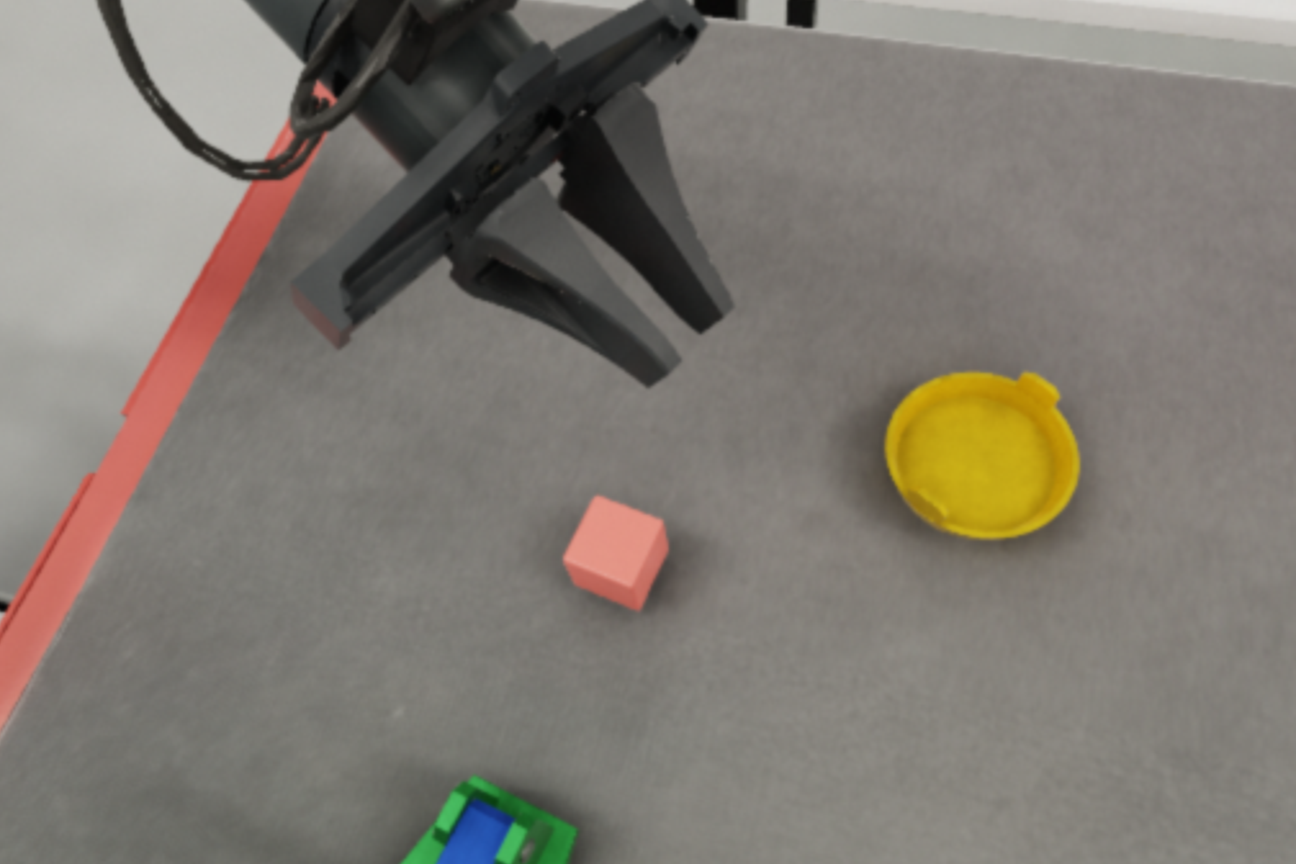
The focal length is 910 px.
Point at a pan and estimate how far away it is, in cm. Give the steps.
Position in the image: (1014, 464)
Edges: (887, 456), (1080, 456)
Size in the image = 1080 - 887 = 193 px
True size ≈ 8.7 cm
Distance from the camera = focal length × true size / size in the image = 910 × 8.7 / 193 = 41.0 cm
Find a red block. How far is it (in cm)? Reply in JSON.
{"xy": [626, 559], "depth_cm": 40.9}
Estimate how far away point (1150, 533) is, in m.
0.431
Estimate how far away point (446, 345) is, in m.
0.516
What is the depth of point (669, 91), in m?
0.584
